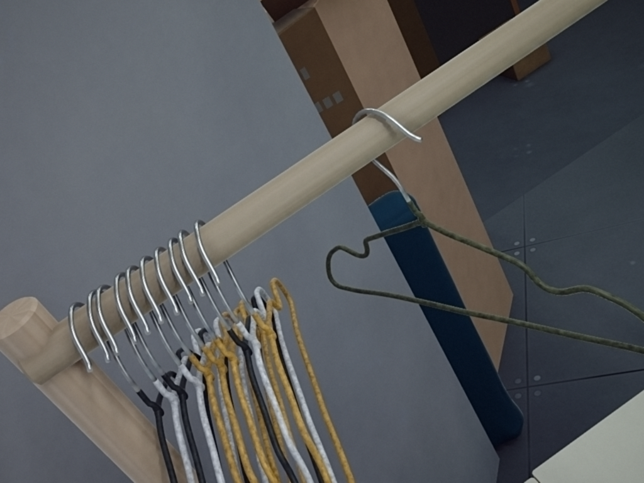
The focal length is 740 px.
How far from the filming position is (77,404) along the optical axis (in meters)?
0.43

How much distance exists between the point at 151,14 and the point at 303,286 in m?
0.40

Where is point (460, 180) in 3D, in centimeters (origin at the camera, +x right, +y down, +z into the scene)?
(32.1, -14.0, 170.8)

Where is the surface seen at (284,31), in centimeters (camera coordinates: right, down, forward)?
(-6.0, -33.8, 118.5)

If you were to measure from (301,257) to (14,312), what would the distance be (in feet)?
2.00

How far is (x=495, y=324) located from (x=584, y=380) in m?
0.25

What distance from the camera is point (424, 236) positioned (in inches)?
50.84

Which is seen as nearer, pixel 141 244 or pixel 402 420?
pixel 141 244

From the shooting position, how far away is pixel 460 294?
1610 millimetres

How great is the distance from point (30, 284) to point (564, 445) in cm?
121.4

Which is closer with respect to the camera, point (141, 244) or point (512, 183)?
point (141, 244)

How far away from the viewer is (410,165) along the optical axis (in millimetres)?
1481

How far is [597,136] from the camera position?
7.560 feet

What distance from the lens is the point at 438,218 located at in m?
1.56

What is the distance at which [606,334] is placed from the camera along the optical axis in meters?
1.68

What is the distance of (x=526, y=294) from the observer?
1.90 metres

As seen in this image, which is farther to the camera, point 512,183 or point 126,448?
point 512,183

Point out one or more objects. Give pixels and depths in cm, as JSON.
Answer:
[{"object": "black hanger", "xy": [193, 451], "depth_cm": 43.6}, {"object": "mustard-yellow hanger", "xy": [205, 350], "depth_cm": 45.9}, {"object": "white hanger", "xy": [197, 385], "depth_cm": 46.0}]
